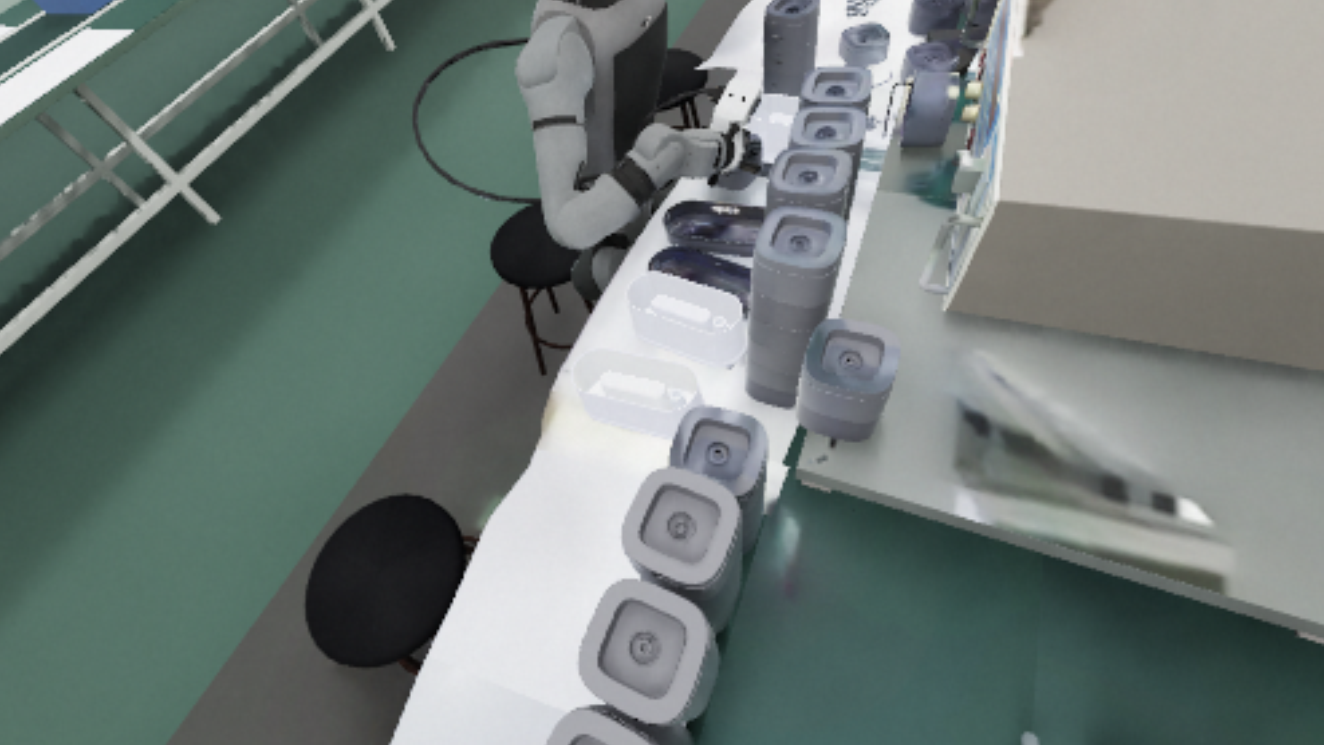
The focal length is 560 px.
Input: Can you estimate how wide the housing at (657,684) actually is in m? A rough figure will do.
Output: I'd put it at 0.08 m.
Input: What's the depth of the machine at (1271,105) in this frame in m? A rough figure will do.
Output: About 0.47 m.
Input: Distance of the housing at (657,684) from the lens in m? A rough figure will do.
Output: 0.36 m, roughly.
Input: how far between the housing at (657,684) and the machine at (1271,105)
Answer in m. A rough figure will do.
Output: ~0.69 m
